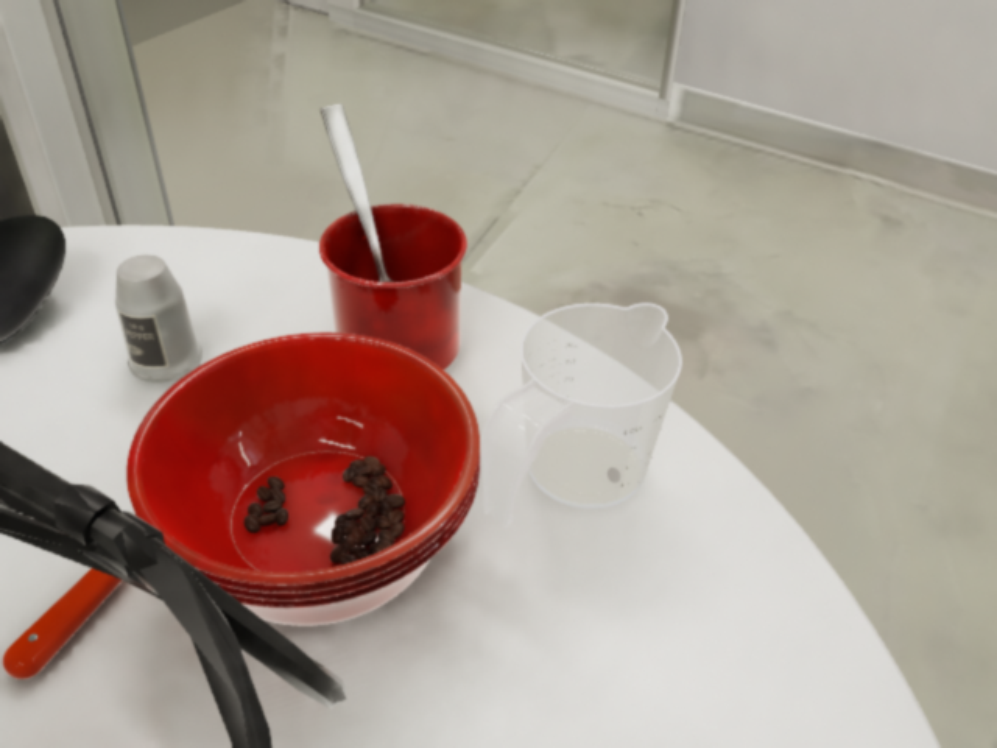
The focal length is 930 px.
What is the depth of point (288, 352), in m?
0.495
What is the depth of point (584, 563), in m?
0.479
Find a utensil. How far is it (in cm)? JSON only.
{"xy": [340, 141], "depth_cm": 56.7}
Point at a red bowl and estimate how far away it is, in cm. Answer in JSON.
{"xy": [234, 429], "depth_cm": 48.9}
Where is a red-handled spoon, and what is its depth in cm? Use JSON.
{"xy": [70, 614], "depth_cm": 43.3}
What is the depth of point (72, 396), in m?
0.561
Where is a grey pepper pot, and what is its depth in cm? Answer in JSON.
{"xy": [137, 285], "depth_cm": 53.3}
